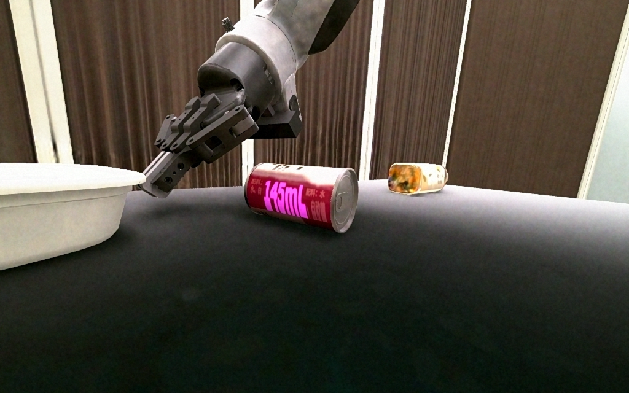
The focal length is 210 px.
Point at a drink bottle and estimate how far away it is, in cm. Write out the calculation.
Position in the image: (419, 181)
Edge pixels: (417, 193), (418, 163)
Span in the image = √((418 - 417)² + (193 - 163)²) = 30 px
Actual span ≈ 5.6 cm
Distance = focal length · actual span / span in the image = 210 · 5.6 / 30 = 39.2 cm
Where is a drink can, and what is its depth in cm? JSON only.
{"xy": [279, 191], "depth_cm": 16.5}
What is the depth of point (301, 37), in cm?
25.4
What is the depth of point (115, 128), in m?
0.618
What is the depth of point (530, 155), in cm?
92.7
